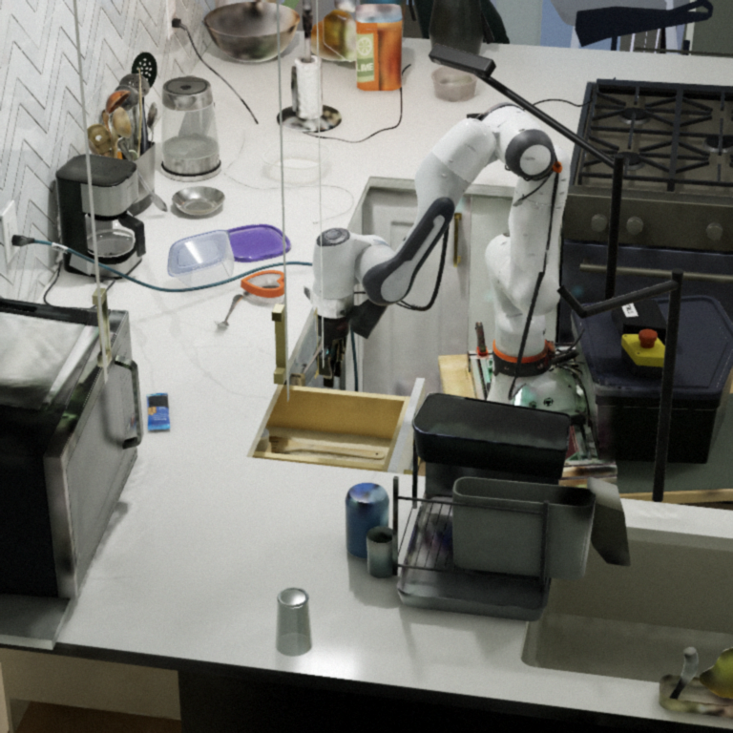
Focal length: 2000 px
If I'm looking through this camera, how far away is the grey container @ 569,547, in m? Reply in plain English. About 3.62 m from the camera.
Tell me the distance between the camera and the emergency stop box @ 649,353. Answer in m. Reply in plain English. Roughly 4.30 m.
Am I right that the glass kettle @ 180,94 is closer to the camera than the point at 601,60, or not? yes
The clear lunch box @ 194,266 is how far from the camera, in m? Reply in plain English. Its depth is about 4.62 m.
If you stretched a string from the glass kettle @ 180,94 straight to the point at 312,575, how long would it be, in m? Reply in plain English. ~1.74 m
